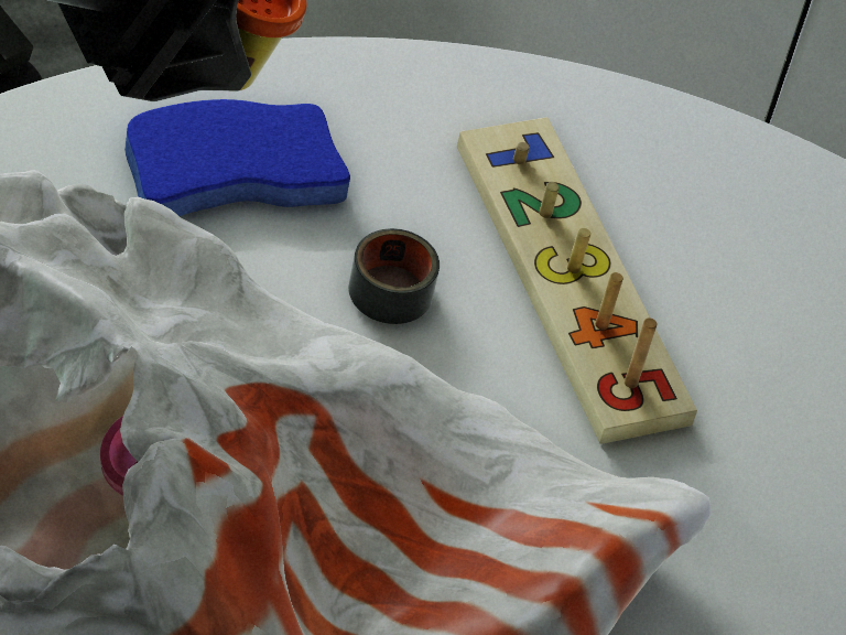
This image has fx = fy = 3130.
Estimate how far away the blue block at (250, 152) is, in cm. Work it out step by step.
Real size ≈ 11.5 cm
Edges: (127, 162), (335, 146)
Size in pixels = √((335 - 127)² + (162 - 146)²) = 209 px
Distance = focal length · real size / size in pixels = 3130 · 11.5 / 209 = 172.2 cm
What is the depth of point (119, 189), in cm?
170.8
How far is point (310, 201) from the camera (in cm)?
171.7
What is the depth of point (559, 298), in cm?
168.6
